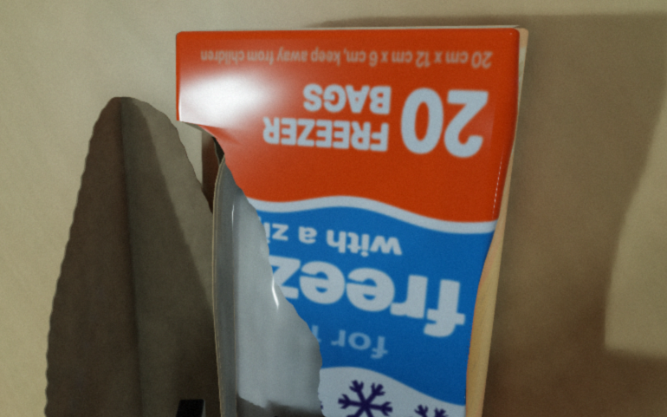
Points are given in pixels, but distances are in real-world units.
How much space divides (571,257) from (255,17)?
0.389 feet

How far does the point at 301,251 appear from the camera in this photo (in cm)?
14.5

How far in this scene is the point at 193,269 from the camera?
0.651ft

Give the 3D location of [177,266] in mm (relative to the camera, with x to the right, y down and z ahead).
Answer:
(-53, 20, 199)

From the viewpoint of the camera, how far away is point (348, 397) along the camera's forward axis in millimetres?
147

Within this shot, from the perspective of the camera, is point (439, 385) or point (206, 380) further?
point (206, 380)

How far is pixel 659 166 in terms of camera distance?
0.168 meters

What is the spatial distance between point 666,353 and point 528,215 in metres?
0.053

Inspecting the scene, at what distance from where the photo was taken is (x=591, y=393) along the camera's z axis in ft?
0.616

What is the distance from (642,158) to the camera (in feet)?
0.555

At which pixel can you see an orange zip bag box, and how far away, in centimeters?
(352, 181), 13.7 centimeters

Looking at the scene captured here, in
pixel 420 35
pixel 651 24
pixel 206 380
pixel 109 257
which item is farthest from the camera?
pixel 206 380

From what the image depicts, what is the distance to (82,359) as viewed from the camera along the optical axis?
0.583ft

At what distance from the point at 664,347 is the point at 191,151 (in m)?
0.157

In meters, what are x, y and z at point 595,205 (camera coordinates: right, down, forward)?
(0.071, 0.000, 0.175)

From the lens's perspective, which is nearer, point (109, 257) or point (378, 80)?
point (378, 80)

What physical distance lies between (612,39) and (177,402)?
0.579 feet

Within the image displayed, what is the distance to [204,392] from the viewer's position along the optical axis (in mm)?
211
